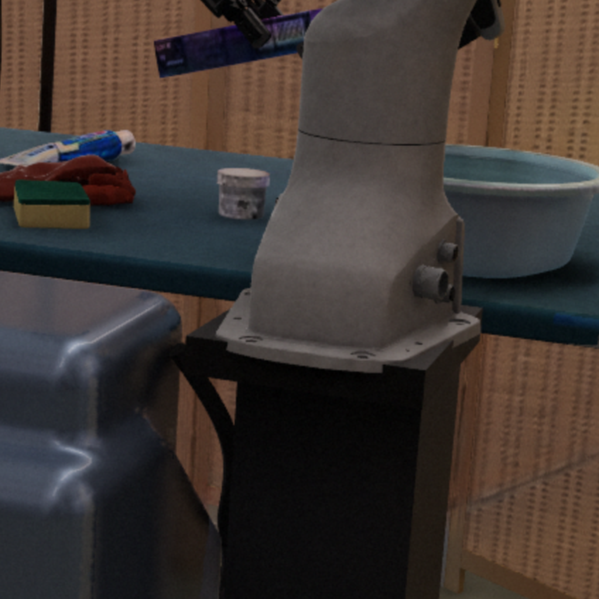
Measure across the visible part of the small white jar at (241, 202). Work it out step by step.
Physical size ~ 4.9 cm
Edges: (219, 201), (265, 204)
Size in pixels = sqrt((265 - 219)**2 + (204 - 201)**2) = 46 px
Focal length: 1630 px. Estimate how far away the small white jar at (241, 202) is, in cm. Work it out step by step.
Depth = focal length * physical size / size in pixels = 1630 * 4.9 / 46 = 173.6 cm
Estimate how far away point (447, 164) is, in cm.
167.8
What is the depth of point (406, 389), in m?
1.088
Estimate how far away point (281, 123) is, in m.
2.772
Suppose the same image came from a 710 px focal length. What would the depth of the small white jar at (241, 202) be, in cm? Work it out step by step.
Depth = focal length * physical size / size in pixels = 710 * 4.9 / 46 = 75.6 cm
